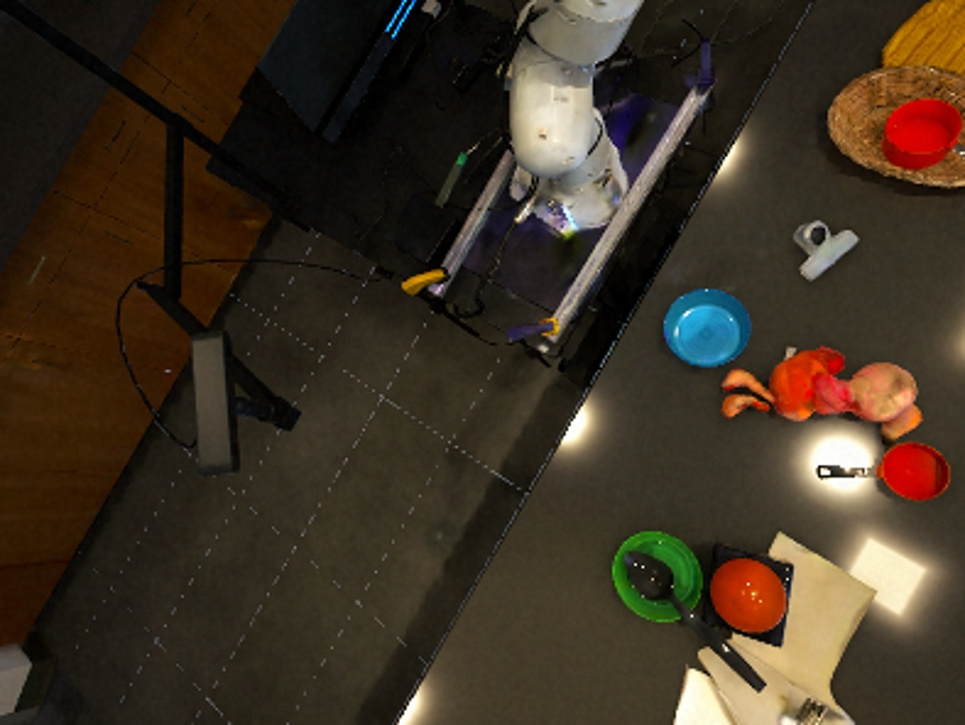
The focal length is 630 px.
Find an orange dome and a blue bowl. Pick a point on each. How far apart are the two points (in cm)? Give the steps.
Orange dome: at (750, 608), depth ≈ 77.0 cm
Blue bowl: at (726, 336), depth ≈ 96.1 cm
Difference across the image ≈ 33.6 cm
Depth difference = 96.1 - 77.0 = 19.1 cm
Straight-line distance = sqrt(difference across the image^2 + depth difference^2) = sqrt(33.6^2 + 19.1^2) = 38.6 cm
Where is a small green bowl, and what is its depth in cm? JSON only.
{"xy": [691, 586], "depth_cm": 90.2}
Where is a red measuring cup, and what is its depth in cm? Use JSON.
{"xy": [922, 145], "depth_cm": 90.8}
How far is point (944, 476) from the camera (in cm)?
81.1
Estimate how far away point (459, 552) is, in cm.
197.2
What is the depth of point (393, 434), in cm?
214.8
